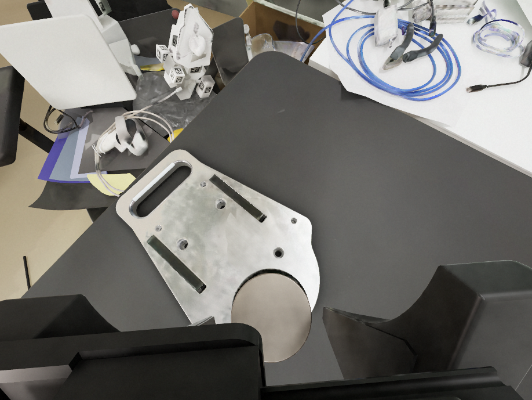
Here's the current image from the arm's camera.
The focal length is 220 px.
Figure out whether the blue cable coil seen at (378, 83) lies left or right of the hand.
Pretty sure it's right.

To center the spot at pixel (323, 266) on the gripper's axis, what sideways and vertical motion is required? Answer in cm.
To line the gripper up with the spot at pixel (323, 266) in its own frame, it should move 7.8cm to the right and 6.0cm down.

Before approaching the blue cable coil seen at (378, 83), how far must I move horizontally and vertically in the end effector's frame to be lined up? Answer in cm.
The in-plane displacement from the gripper axis to the blue cable coil seen at (378, 83) amounts to 22.0cm to the right and 17.4cm up.

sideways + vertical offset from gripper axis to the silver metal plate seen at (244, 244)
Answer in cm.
The alignment correction needed for the silver metal plate seen at (244, 244) in the gripper's own frame is 2.5cm to the left and 2.7cm down.

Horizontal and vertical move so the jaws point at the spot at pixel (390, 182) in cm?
Move 19.3cm to the right and 3.1cm up.

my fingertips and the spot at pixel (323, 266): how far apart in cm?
The fingertips are 15.8cm from the spot at pixel (323, 266).

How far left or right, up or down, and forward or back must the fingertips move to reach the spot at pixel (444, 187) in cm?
I'd say 27.1cm to the right, 2.4cm up and 18.9cm forward.

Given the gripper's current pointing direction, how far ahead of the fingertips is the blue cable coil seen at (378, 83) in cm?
Approximately 34.0cm.

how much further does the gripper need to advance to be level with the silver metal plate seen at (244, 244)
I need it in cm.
Approx. 13.0cm.

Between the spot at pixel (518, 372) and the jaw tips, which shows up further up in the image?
In the image, the jaw tips appear further up.

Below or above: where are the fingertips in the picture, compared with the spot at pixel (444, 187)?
In the picture, the fingertips are below the spot at pixel (444, 187).

